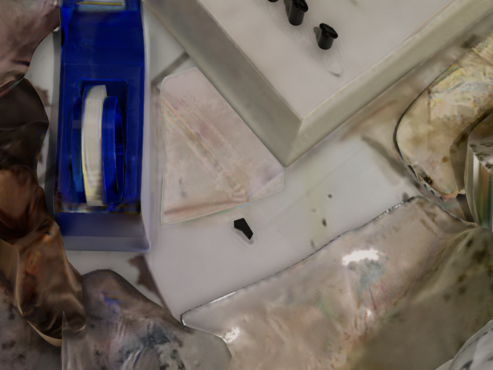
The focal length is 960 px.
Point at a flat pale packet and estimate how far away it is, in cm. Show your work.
Location: (207, 139)
Endpoints: (184, 69), (226, 209)
Size in pixels = √((226 - 184)² + (209 - 69)²) = 146 px
Actual size ≈ 11.2 cm
Distance from the camera = focal length × actual size / size in pixels = 960 × 11.2 / 146 = 73.6 cm
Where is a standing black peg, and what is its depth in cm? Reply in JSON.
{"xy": [299, 14], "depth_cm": 61.2}
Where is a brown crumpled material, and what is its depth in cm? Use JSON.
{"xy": [56, 284], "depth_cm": 63.3}
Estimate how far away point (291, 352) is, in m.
0.651
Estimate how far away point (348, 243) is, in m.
0.686
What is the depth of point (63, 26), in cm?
65.2
